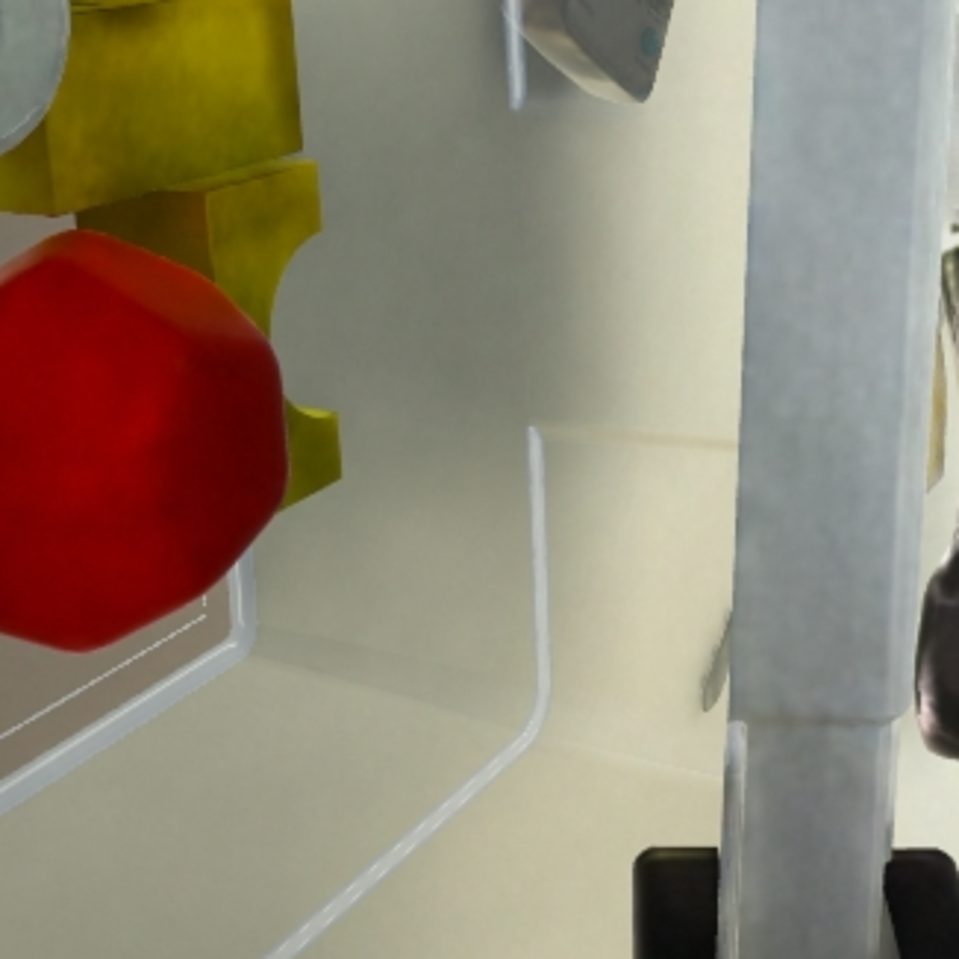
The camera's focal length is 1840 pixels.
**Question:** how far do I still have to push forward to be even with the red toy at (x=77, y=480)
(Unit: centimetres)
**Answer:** 9.5 cm

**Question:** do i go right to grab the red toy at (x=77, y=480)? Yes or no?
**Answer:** no

